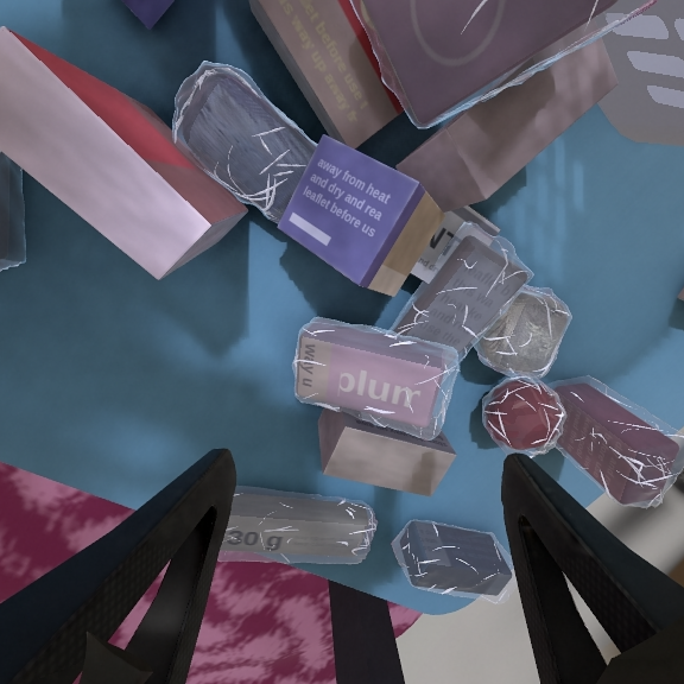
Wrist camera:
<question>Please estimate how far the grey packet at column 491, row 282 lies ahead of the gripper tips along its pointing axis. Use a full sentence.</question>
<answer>Moving straight along its axis, the tool tip reaches the level of the grey packet at column 491, row 282 after 0.068 m.</answer>
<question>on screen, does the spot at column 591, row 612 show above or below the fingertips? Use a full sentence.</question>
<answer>The spot at column 591, row 612 appears below the fingertips in the photo.</answer>
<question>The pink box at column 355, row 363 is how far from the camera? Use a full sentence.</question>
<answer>The estimated depth of the pink box at column 355, row 363 from the camera is 0.145 m.</answer>
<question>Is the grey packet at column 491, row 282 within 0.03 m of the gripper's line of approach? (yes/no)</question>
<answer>No</answer>
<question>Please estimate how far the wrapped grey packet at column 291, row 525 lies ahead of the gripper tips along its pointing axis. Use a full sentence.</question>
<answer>The remaining forward travel before the fingers are even with the wrapped grey packet at column 291, row 525 is 0.041 m.</answer>
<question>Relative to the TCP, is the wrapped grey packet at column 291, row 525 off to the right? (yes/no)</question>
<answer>No</answer>
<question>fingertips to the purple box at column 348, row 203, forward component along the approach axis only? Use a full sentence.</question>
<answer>The axial distance from the jaws to the purple box at column 348, row 203 is 0.054 m.</answer>
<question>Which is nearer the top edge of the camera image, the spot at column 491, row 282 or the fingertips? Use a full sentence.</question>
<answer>The spot at column 491, row 282 is closer to the top edge than the fingertips.</answer>
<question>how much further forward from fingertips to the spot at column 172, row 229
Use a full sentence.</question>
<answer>Moving straight along its axis, the tool tip reaches the level of the spot at column 172, row 229 after 0.014 m.</answer>
